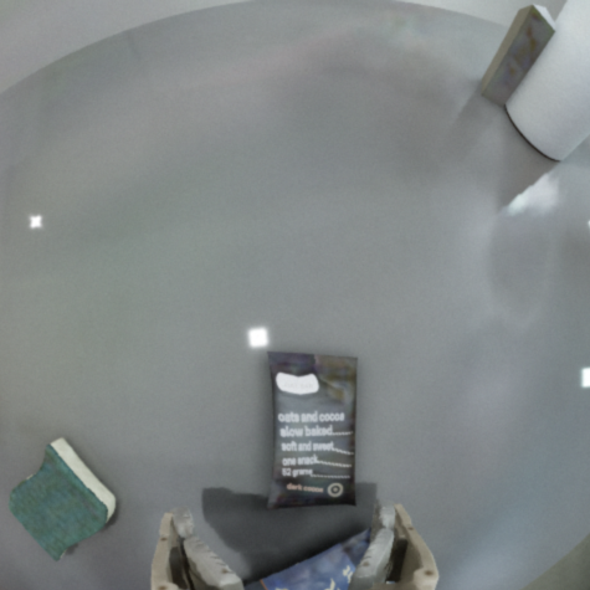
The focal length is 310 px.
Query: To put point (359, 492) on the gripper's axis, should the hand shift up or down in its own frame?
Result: down
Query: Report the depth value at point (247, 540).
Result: about 196 millimetres
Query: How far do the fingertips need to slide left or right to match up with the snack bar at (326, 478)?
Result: 33 millimetres right
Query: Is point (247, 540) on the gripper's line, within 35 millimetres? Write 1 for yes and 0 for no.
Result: 0
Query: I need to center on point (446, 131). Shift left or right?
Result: right
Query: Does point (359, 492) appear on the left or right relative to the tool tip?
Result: right
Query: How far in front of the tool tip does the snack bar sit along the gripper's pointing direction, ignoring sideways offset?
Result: about 35 millimetres
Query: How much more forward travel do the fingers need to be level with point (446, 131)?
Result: about 71 millimetres
